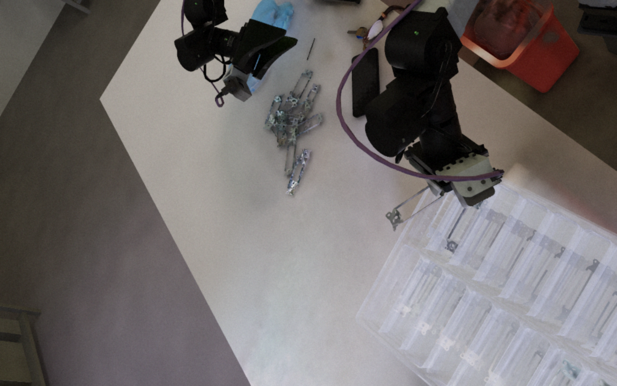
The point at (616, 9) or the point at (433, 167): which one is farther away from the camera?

the point at (616, 9)

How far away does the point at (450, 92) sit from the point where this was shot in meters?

0.880 m

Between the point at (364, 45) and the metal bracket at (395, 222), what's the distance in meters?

0.746 m

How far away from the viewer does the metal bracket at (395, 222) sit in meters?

1.031 m

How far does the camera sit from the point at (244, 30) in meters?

1.409 m

